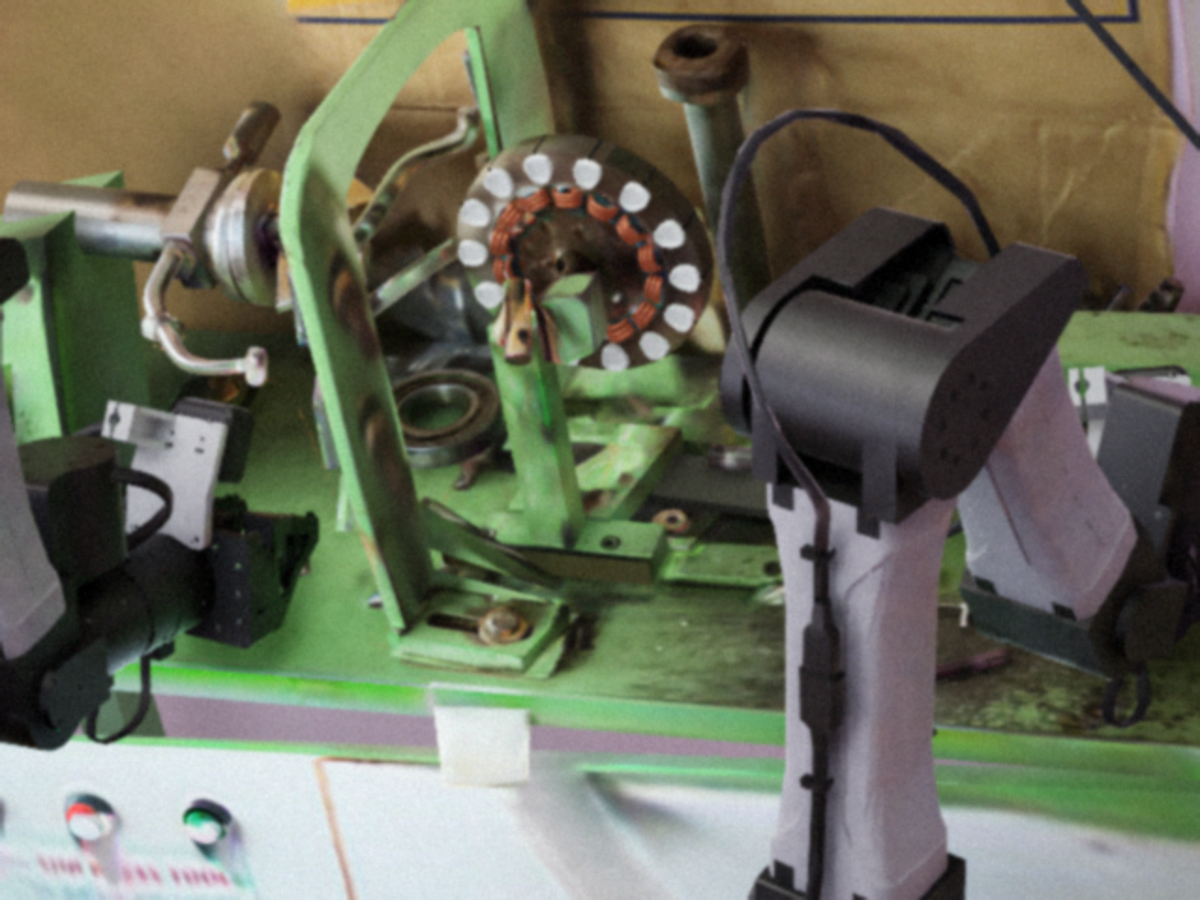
Q1. How wide is the white paper slip where the fingers would close on it?
(a) 0.05 metres
(b) 0.07 metres
A1. (a)

Q2. How far from the dark reddish-brown rod at <964, 662> is the white paper slip at <480, 764>?
(a) 0.51 metres
(b) 0.27 metres
A2. (b)

Q3. depth of the dark grey pipe at <722, 53>
(a) 1.60 metres
(b) 0.84 metres
A3. (a)

